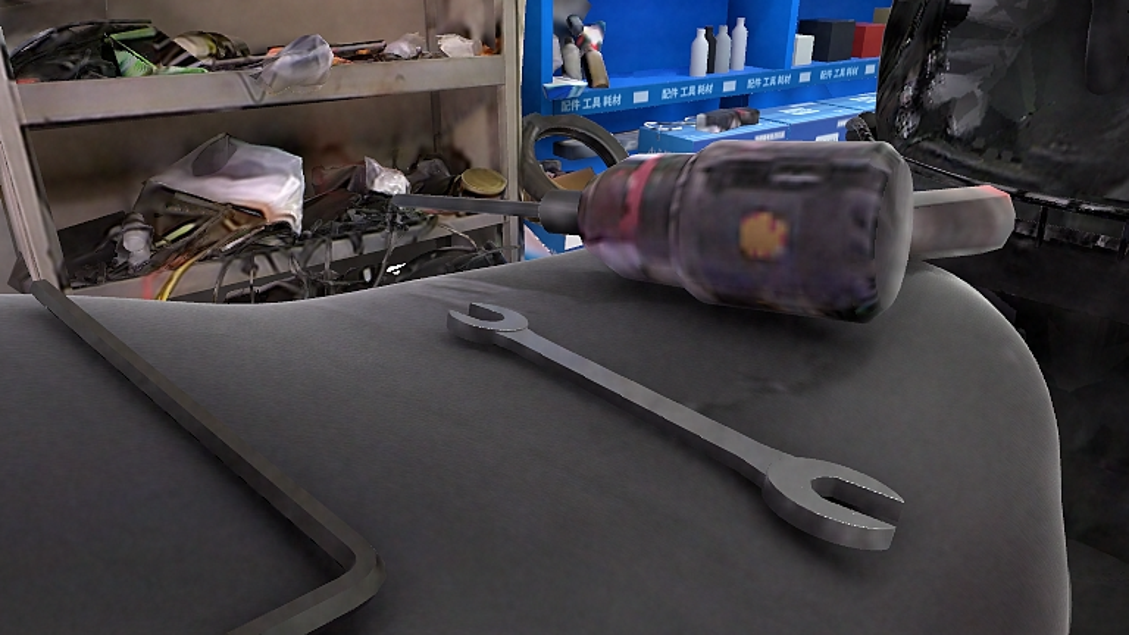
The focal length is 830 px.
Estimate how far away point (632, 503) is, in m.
0.19
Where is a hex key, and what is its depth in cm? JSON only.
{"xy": [359, 562], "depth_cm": 11.7}
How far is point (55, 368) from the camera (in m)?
0.17
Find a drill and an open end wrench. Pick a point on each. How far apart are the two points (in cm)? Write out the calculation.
Drill: at (801, 207), depth ≈ 27.8 cm
Open end wrench: at (803, 499), depth ≈ 19.4 cm
Offset across the image ≈ 8.2 cm
Depth offset = 27.8 - 19.4 = 8.4 cm
Distance = √(offset across the image² + depth offset²) = √(8.2² + 8.4²) = 11.7 cm
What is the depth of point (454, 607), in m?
0.13
